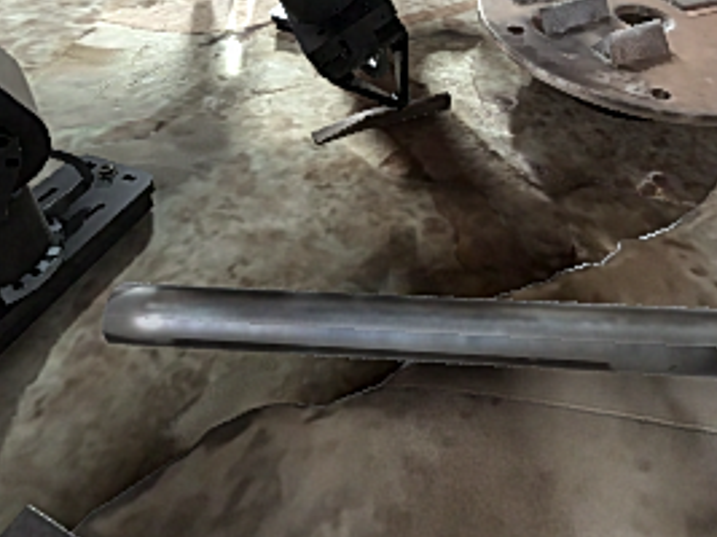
Input: The point at column 436, row 30 vs the small metal bar at column 431, row 103: how much deeper into the scene is the first? I need it in centimeters. Digits only.
Output: 11.3
Input: The point at column 138, row 240 is how far from the camera? I need it in centimeters. Digits only.
Output: 42.3
Input: depth of the point at column 712, row 79
I need it in centimeters. Digits only.
Output: 41.1
Input: what's the real distance the small metal bar at column 431, row 103 to the point at column 667, row 500
I need it in centimeters. Digits only.
Output: 37.4
